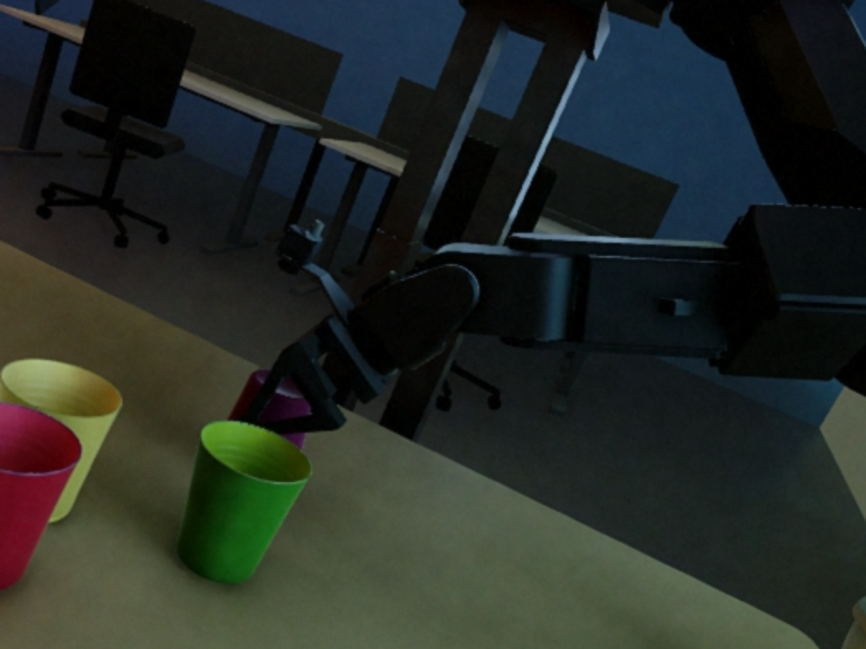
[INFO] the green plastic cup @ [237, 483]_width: 6 cm
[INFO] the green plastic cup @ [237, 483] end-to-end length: 10 cm
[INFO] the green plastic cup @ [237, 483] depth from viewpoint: 54 cm
